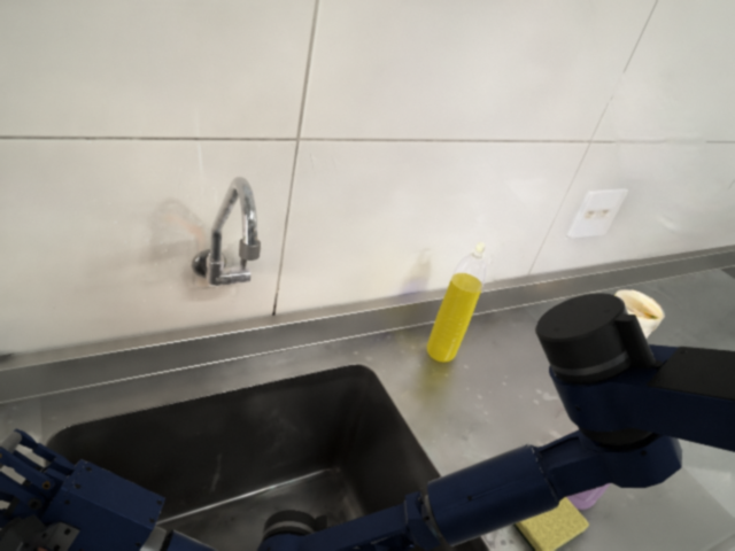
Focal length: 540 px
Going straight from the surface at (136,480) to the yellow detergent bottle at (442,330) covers 56.3 centimeters.
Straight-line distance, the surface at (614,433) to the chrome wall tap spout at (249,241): 37.2 centimeters.
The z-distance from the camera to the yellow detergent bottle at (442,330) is 95.9 centimeters.
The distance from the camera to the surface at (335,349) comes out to 97.3 centimeters.
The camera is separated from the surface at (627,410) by 42.9 centimeters.
